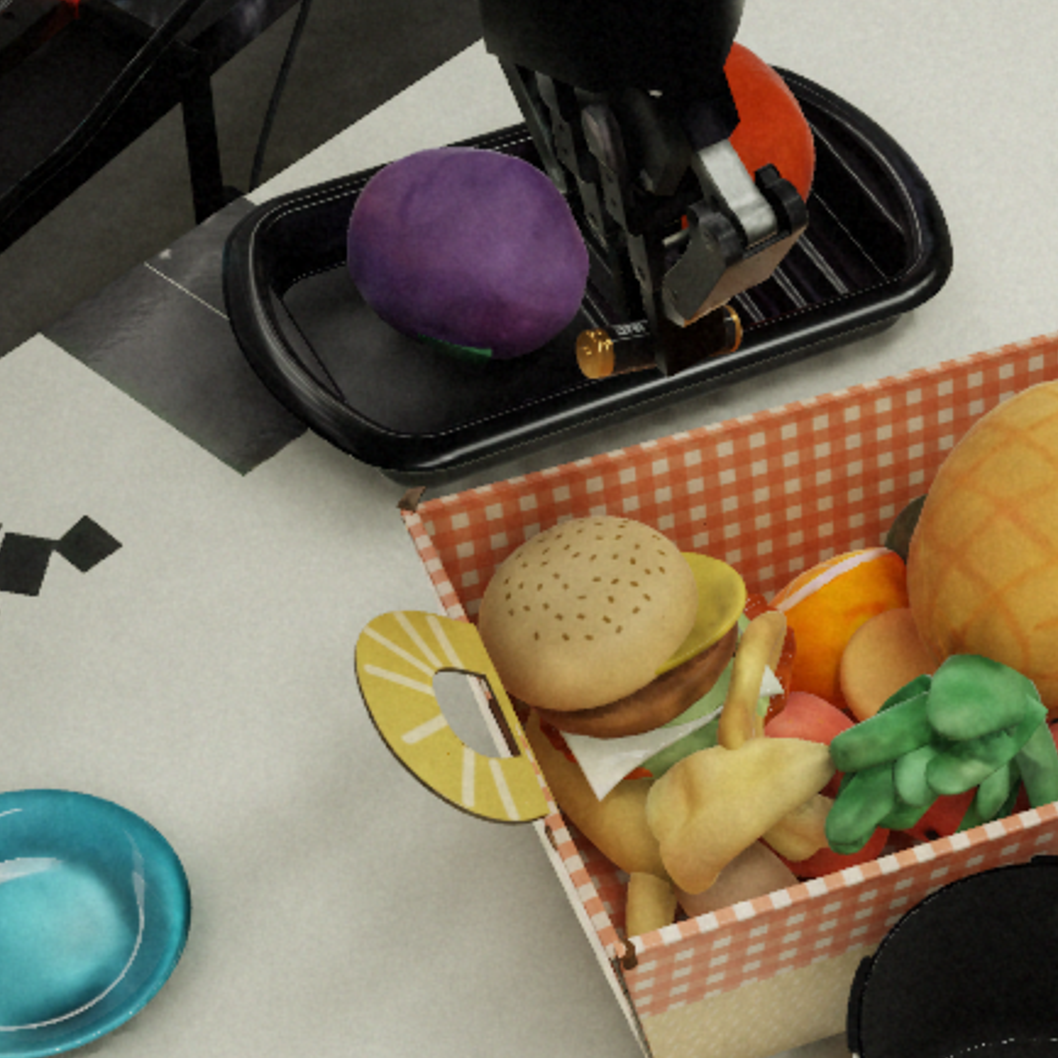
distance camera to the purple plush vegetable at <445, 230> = 106 cm
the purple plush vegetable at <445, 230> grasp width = 8 cm
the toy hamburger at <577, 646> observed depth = 89 cm
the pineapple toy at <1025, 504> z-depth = 88 cm
